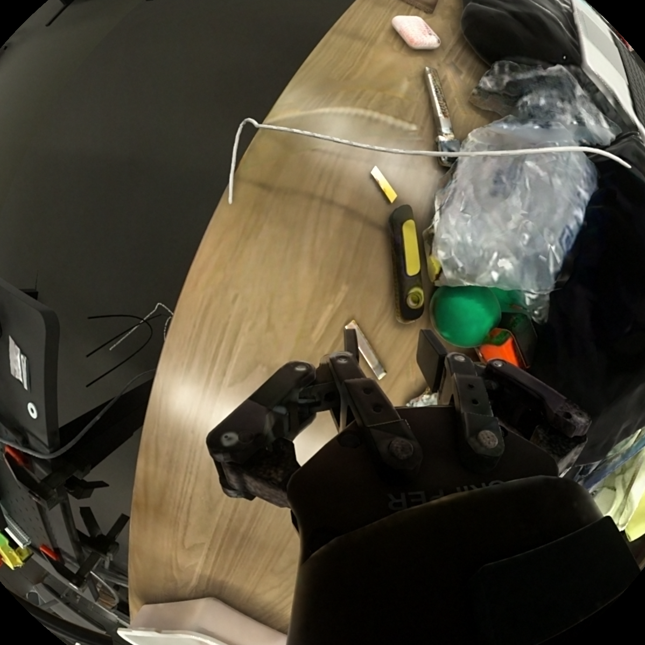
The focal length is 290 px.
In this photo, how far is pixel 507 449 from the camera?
0.224 ft

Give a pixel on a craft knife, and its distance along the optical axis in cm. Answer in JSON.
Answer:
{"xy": [408, 260], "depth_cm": 22.8}

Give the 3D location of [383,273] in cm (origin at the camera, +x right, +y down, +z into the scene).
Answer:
(5.3, -4.2, 24.3)

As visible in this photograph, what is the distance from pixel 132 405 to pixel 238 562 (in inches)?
18.08

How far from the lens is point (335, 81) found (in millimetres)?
223

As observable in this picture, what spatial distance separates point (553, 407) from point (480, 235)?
147 millimetres

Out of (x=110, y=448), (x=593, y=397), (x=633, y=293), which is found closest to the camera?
(x=633, y=293)

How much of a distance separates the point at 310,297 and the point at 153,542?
1.300 feet

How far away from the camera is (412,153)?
6.68 inches

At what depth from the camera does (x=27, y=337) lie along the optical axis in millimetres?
181

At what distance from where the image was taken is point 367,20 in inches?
8.42

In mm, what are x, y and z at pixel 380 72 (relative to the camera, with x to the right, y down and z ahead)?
(66, -274, 224)

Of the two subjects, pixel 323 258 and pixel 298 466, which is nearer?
pixel 298 466

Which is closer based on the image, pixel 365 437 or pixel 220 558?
pixel 365 437

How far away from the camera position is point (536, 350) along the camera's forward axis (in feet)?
0.650

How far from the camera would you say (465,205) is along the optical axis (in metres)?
0.196

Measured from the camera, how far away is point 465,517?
3.0 centimetres

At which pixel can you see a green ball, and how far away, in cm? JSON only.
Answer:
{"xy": [455, 315], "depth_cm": 21.7}

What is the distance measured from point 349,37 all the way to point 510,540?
414 mm
